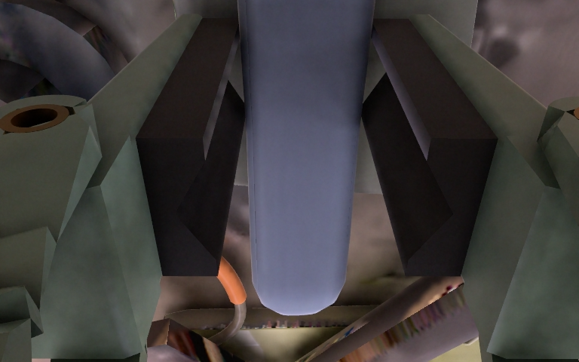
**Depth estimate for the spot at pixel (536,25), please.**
~13.5 centimetres

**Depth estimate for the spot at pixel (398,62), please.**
~7.4 centimetres

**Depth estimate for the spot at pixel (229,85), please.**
~10.1 centimetres

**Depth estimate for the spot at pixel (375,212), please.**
~17.1 centimetres

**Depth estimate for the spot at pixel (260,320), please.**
~19.1 centimetres

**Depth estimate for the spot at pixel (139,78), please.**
~6.6 centimetres

